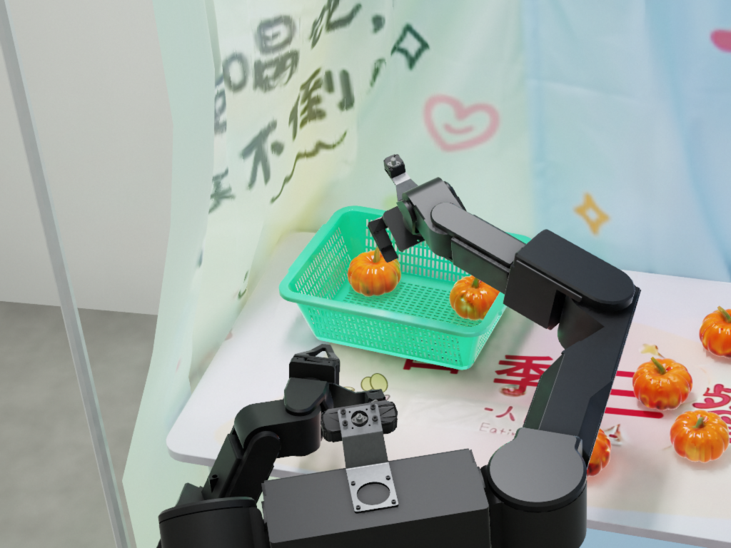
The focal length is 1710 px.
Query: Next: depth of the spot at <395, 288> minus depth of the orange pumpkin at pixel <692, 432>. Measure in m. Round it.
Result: Taking the orange pumpkin at pixel <692, 432> as the reference, the spot at <395, 288> is farther away by 0.4 m.
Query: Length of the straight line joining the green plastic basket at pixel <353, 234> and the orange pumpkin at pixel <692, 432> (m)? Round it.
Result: The straight-line distance between the green plastic basket at pixel <353, 234> and the orange pumpkin at pixel <692, 432> is 0.7 m.
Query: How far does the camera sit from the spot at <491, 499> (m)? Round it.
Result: Judging by eye, the spot at <491, 499> is 2.0 m from the camera.
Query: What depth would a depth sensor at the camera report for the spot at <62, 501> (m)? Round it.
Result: The estimated depth of the spot at <62, 501> from the camera is 3.5 m.
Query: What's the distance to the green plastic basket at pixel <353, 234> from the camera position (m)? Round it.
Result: Along the camera's viewing axis, the green plastic basket at pixel <353, 234> is 2.8 m out.
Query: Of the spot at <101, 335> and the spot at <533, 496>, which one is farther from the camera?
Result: In this photo, of the spot at <533, 496> and the spot at <101, 335>, the more distant one is the spot at <101, 335>.
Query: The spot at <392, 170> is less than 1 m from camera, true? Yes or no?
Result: no
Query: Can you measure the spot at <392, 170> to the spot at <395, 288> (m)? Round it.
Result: The spot at <395, 288> lies at a distance from the spot at <392, 170> of about 0.3 m.
